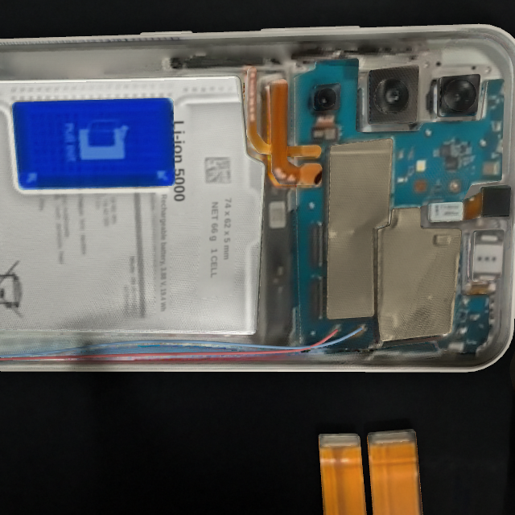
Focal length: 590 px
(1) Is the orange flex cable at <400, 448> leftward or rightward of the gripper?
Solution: right
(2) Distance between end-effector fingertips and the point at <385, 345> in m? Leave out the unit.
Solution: 0.043
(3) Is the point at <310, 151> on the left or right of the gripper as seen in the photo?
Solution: right
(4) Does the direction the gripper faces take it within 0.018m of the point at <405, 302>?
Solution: No
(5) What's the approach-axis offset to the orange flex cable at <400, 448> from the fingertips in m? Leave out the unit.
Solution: 0.011
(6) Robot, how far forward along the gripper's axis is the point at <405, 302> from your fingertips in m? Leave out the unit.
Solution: 0.024
